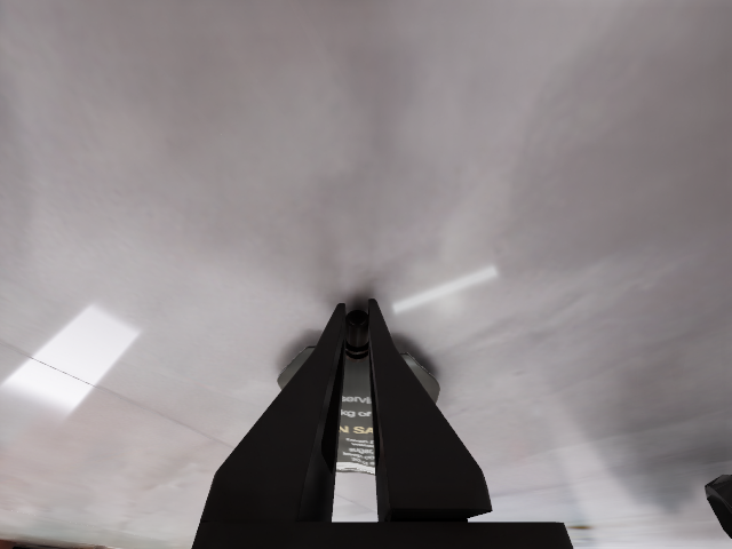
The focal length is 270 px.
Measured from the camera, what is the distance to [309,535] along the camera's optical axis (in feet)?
0.16

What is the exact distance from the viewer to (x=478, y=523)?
0.05 meters

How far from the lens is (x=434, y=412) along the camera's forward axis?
0.219ft

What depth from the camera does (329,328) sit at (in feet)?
0.34

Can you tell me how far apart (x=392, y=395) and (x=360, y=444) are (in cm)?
15.5

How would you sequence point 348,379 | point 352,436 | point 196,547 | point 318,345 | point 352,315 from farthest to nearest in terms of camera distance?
point 352,436 > point 348,379 > point 352,315 > point 318,345 > point 196,547

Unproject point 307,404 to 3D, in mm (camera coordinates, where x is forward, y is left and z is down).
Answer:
(72, 16, 34)

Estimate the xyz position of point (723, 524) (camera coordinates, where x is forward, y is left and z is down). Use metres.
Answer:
(0.187, -0.244, 0.170)

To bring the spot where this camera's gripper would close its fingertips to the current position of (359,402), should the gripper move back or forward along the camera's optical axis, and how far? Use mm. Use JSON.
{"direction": "forward", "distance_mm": 32}

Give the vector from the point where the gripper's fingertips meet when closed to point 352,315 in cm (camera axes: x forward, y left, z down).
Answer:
(0.0, 0.2, 0.3)

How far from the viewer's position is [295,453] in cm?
6.1

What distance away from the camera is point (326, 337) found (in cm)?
9.8

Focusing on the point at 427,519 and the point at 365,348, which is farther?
the point at 365,348

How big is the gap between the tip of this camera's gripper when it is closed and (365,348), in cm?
1.9

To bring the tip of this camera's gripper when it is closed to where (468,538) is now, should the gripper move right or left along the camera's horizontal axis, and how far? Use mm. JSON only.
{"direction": "right", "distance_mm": 23}

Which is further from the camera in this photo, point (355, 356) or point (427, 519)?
point (355, 356)

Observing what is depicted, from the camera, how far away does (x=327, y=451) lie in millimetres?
102

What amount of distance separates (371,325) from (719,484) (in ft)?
0.82

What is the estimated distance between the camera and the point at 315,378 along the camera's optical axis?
81 millimetres

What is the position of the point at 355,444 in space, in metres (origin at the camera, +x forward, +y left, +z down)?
(0.198, 0.008, 0.123)

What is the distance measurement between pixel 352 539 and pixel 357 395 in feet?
0.35

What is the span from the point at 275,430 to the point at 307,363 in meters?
0.02

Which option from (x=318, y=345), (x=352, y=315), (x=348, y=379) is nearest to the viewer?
(x=318, y=345)

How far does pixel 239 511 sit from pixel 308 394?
28mm

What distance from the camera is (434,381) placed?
0.496 feet

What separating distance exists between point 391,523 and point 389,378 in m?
0.03

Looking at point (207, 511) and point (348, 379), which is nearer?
point (207, 511)
